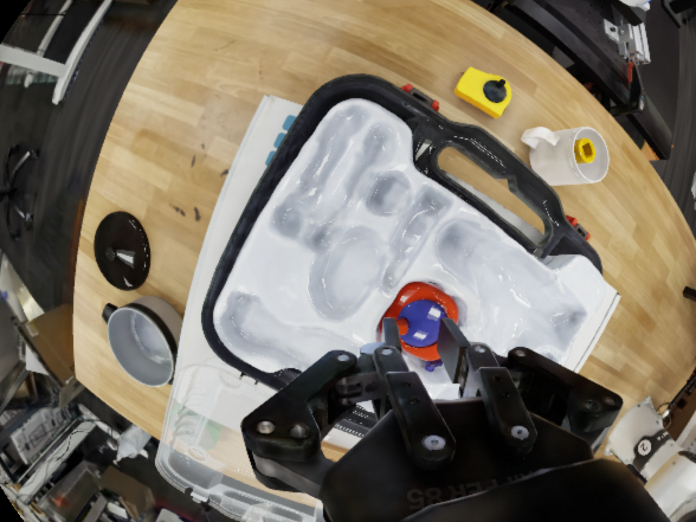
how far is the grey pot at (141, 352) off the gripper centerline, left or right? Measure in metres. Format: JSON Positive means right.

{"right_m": -0.378}

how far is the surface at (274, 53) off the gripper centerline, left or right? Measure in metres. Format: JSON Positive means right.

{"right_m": -0.141}

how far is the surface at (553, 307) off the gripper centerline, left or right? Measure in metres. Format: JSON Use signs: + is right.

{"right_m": 0.134}

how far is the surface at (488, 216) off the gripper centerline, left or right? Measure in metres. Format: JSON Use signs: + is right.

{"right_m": 0.058}

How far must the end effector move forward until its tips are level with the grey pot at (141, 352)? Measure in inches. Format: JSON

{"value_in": 6.3}

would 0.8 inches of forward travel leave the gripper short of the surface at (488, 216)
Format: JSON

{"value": true}

